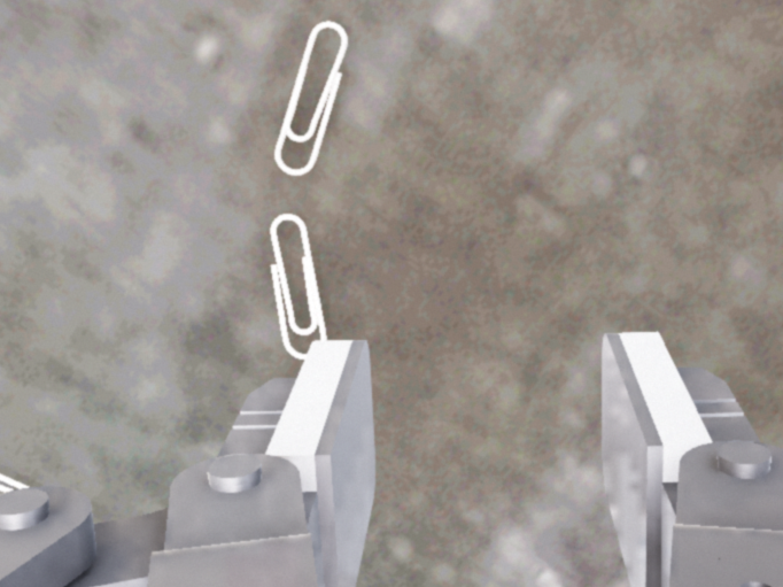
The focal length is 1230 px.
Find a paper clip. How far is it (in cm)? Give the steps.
Position in the image: (311, 286)
Edges: (281, 214), (304, 335)
Apparent size = √((304 - 281)² + (335 - 214)²) = 123 px
True size ≈ 2.4 cm
Depth = focal length × true size / apparent size = 1230 × 2.4 / 123 = 24.0 cm
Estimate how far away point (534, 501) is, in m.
0.249
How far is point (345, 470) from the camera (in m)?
0.133
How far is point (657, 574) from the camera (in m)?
0.127
